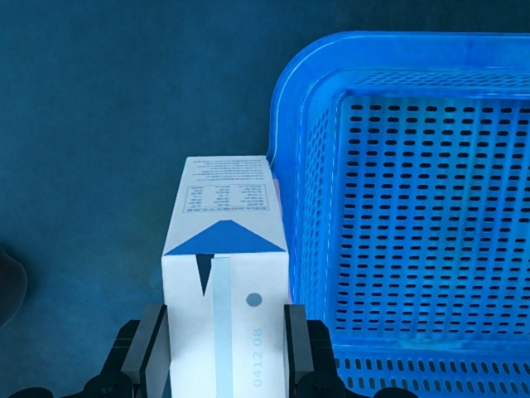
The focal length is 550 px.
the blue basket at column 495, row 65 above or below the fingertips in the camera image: above
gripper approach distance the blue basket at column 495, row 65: 0.10 m
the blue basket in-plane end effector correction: right by 0.12 m; up by 0.08 m
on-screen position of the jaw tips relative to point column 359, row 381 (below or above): above
